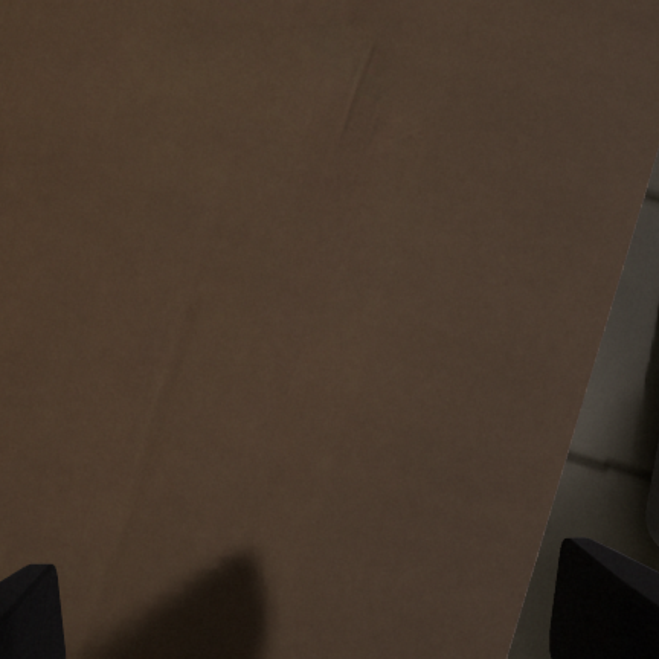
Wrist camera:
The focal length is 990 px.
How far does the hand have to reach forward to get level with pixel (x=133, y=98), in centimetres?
~10.7 centimetres.

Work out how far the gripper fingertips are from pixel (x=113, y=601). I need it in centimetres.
~9.1 centimetres.

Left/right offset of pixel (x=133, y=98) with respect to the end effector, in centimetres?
Left by 3.1 centimetres.

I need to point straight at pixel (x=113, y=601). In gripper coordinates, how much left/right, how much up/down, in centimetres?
Left by 3.4 centimetres, down by 5.2 centimetres.

